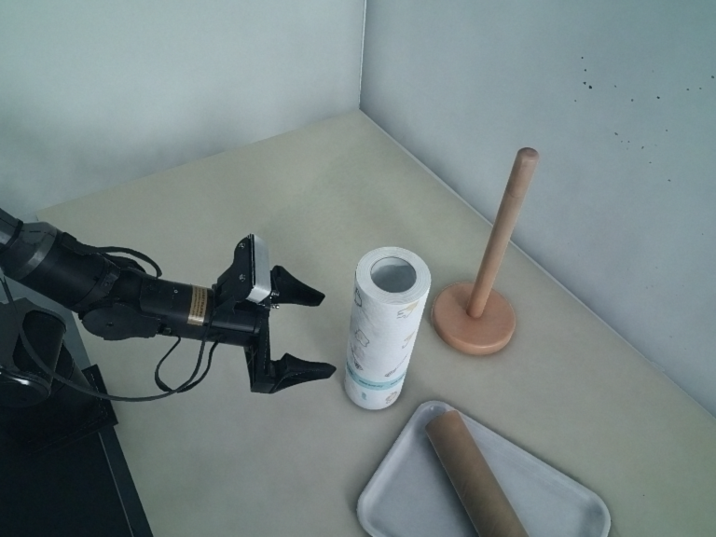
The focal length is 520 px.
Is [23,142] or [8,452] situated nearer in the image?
[8,452]

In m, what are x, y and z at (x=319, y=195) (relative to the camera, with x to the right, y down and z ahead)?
(-0.075, -0.142, 1.007)

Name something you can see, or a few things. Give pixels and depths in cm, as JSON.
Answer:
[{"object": "white paper towel roll", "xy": [377, 310], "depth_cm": 53.7}, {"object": "brown cardboard tube", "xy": [449, 424], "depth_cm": 64.5}, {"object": "wooden paper towel holder", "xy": [475, 333], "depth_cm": 77.8}]

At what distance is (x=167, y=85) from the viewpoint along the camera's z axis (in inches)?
36.43

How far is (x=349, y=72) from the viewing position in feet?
3.721

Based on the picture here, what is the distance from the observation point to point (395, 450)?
0.661 meters

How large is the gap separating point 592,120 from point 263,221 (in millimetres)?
561

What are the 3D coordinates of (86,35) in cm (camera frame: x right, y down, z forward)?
(-42.0, -35.9, 80.2)

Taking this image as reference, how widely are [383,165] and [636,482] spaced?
709 mm

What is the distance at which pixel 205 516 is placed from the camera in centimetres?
61.0

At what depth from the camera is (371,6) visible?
1.032 meters

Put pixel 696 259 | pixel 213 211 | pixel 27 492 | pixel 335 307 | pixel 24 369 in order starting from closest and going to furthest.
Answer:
pixel 24 369, pixel 27 492, pixel 696 259, pixel 335 307, pixel 213 211

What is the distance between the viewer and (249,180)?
3.371 ft

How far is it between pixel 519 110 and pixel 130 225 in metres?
0.690

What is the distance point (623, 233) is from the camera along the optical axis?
2.428 ft

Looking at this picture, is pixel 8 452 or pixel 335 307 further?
pixel 335 307

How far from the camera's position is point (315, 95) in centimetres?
112.4

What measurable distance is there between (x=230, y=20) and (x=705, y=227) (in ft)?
2.641
